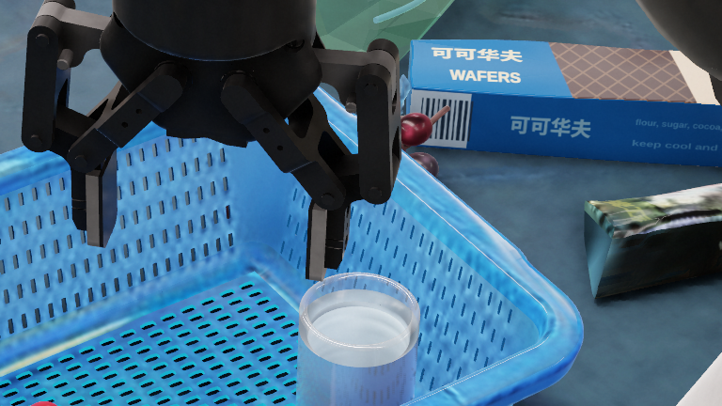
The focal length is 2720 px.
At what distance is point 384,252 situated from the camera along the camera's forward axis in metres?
1.329

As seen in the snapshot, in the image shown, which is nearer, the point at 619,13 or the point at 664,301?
the point at 664,301

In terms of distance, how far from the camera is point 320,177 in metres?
1.028

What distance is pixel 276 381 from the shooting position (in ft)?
4.380

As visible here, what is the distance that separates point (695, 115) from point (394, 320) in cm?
30.5

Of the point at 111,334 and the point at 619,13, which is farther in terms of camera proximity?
the point at 619,13

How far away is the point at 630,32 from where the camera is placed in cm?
160.1

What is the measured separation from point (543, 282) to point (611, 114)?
243 mm

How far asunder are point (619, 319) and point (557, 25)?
268 millimetres

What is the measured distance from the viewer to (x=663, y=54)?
1.509m

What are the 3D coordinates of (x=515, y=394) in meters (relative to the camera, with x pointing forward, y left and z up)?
(1.205, -0.068, -0.085)

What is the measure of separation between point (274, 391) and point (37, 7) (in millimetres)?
363

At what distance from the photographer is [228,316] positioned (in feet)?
4.527

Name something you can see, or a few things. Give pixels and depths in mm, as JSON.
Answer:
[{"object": "blue basket", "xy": [256, 207], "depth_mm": 1399}, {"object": "dark red grapes", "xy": [414, 124], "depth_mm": 1447}]

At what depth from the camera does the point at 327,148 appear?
1.043 metres

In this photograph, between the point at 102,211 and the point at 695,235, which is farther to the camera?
the point at 695,235

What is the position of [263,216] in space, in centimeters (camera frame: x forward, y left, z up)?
(140.0, 5.0, -0.7)

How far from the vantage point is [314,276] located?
105.9 centimetres
